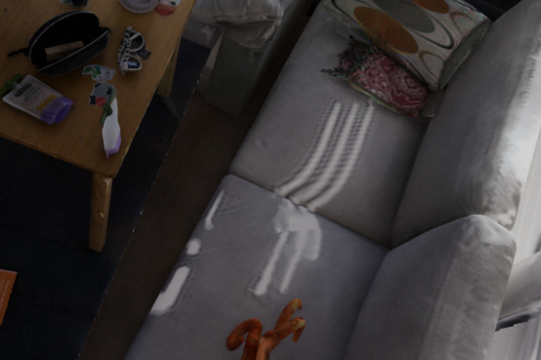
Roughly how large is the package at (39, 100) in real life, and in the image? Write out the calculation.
Physical size ≈ 11.4 cm
Endpoints: (12, 85), (65, 116)
Size in pixels = sqrt((65 - 12)^2 + (116 - 85)^2) = 61 px
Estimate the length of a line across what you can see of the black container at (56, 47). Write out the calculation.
Physical size ≈ 16.3 cm
Endpoints: (33, 64), (98, 20)
Size in pixels = sqrt((98 - 33)^2 + (64 - 20)^2) = 78 px
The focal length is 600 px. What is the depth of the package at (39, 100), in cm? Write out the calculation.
Depth = focal length * physical size / size in pixels = 600 * 11.4 / 61 = 112.1 cm
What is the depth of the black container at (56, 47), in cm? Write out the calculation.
Depth = focal length * physical size / size in pixels = 600 * 16.3 / 78 = 125.4 cm
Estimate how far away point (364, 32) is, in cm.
204.3
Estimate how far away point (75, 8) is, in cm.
127.0
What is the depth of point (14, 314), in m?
1.49
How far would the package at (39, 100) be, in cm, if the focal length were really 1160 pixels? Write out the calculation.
Depth = focal length * physical size / size in pixels = 1160 * 11.4 / 61 = 216.8 cm
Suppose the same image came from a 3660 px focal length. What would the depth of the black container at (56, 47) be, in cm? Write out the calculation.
Depth = focal length * physical size / size in pixels = 3660 * 16.3 / 78 = 764.8 cm
